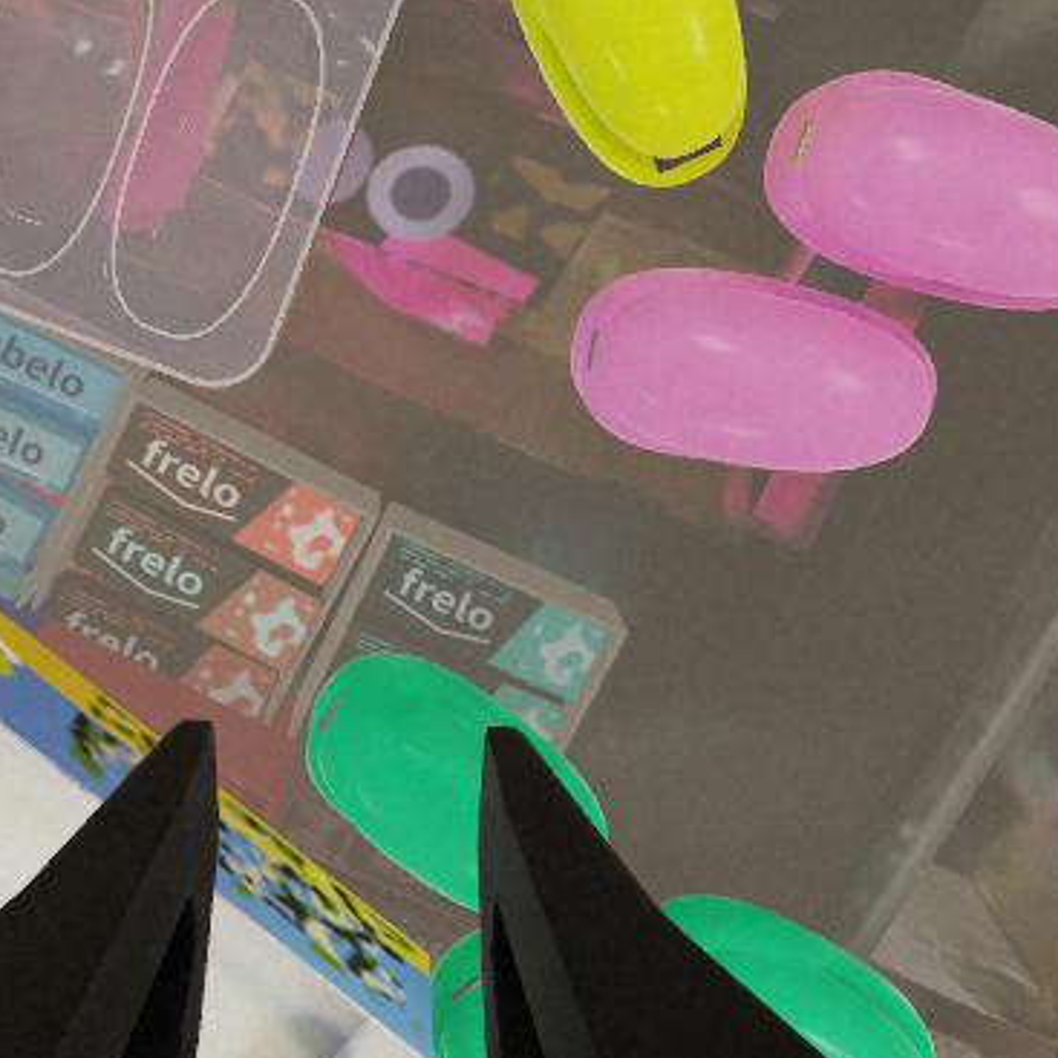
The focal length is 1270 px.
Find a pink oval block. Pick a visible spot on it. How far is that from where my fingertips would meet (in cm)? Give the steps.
Where the fingertips would meet: pixel (349, 776), depth ≈ 11.5 cm
Pink oval block: pixel (776, 384), depth ≈ 19.2 cm
Forward = object depth − fingertip depth = 19.2 − 11.5 = 7.7 cm
Right of the fingertips ≈ 6.4 cm
Down from the fingertips ≈ -3.8 cm
Straight-line distance = √(forward² + right² + down²) = √(7.7² + 6.4² + (-3.8)²) = 10.7 cm
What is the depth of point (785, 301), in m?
0.197
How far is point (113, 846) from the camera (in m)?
0.086
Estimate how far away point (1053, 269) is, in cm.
18.8
